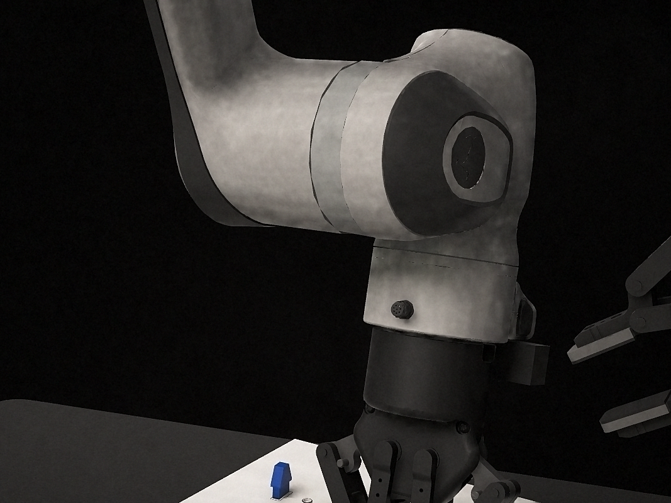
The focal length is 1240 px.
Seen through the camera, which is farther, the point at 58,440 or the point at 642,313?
the point at 58,440

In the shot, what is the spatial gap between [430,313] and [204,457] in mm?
465

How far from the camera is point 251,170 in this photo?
0.675 metres

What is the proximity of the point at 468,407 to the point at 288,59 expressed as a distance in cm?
22.5

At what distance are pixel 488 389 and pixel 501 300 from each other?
0.183ft

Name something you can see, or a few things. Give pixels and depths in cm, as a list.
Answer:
- small blue block (281, 485): 101.5 cm

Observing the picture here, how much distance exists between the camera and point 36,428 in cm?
117.0

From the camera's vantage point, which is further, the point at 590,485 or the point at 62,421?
the point at 62,421

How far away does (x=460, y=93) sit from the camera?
25.59 inches

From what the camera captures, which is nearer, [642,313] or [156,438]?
[642,313]

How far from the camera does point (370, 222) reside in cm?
65.2

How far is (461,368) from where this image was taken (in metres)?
0.720

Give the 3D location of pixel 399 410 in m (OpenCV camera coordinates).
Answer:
(0.037, 0.092, 0.721)

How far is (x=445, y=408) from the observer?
2.354 ft

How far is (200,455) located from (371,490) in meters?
0.401

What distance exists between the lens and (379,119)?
62.9 cm

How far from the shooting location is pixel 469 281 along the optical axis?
0.712 metres

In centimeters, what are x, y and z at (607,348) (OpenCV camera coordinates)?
(14.2, 5.0, 64.8)
